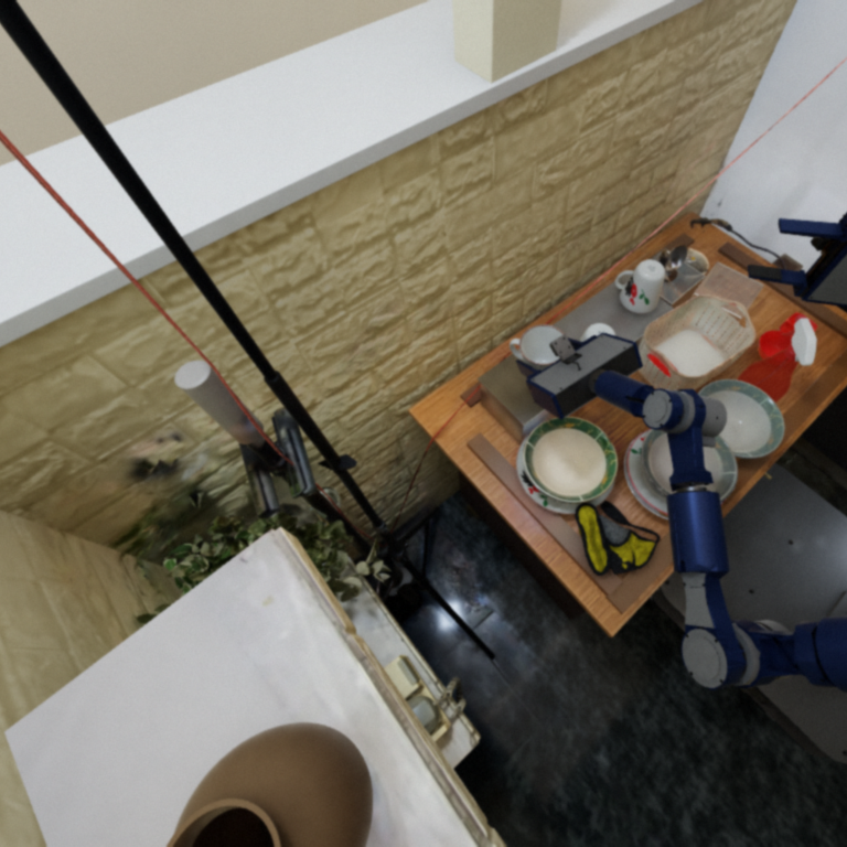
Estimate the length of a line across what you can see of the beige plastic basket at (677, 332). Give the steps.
Real size ≈ 25.0 cm
Edges: (642, 376), (745, 308)
Size in pixels = √((745 - 642)² + (376 - 308)²) = 123 px
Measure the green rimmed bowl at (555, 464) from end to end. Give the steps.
Real size ≈ 17.6 cm
Edges: (523, 460), (617, 460)
Size in pixels = 617 - 523 = 94 px
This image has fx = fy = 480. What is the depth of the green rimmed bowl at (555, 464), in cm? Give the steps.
Distance = focal length × real size / size in pixels = 480 × 17.6 / 94 = 89.9 cm
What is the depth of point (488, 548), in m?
1.577
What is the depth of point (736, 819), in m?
1.263
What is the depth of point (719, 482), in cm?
87.8
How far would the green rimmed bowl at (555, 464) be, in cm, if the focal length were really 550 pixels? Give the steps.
Distance = focal length × real size / size in pixels = 550 × 17.6 / 94 = 103.0 cm
